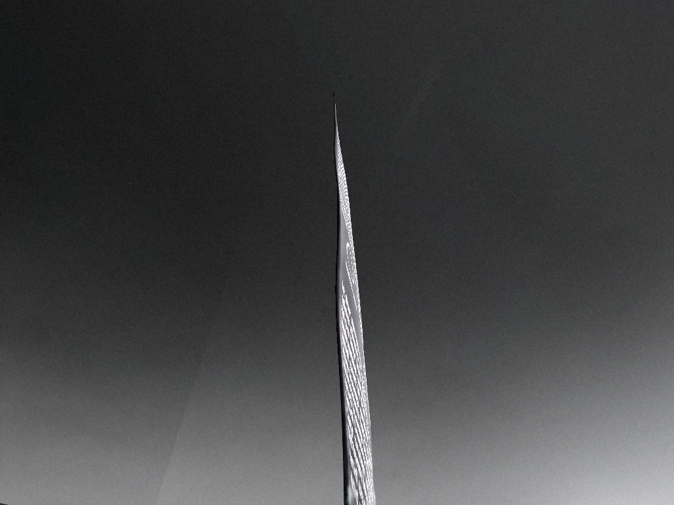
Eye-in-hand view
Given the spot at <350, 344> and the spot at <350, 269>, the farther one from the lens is the spot at <350, 269>.
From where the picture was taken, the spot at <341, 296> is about 0.112 meters away.
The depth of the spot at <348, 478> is 0.074 meters.
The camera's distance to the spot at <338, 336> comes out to 0.093 meters.
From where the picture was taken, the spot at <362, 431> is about 0.104 meters away.
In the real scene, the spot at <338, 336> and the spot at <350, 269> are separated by 0.046 meters, point to point.
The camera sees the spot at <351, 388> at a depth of 0.103 meters.
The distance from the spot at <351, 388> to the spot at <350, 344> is 0.012 meters.
